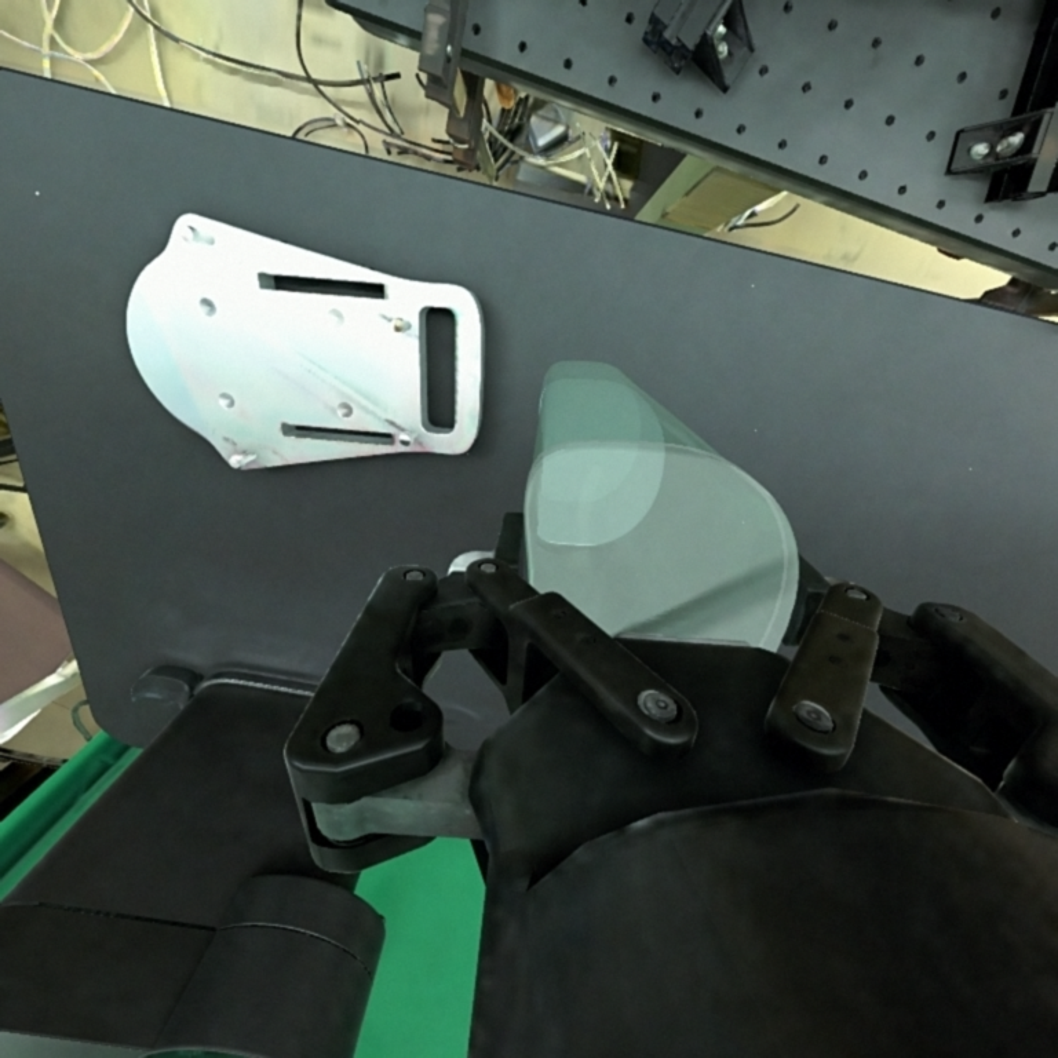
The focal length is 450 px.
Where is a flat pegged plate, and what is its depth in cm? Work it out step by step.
Location: (273, 375)
Opposite edges: (126, 317), (482, 413)
Span in pixels = √((482 − 126)² + (413 − 317)²) = 369 px
Real span ≈ 28.5 cm
Depth = focal length × real span ÷ span in pixels = 450 × 28.5 ÷ 369 = 34.8 cm
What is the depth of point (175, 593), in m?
0.492
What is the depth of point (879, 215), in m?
0.336
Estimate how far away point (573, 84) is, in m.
0.293
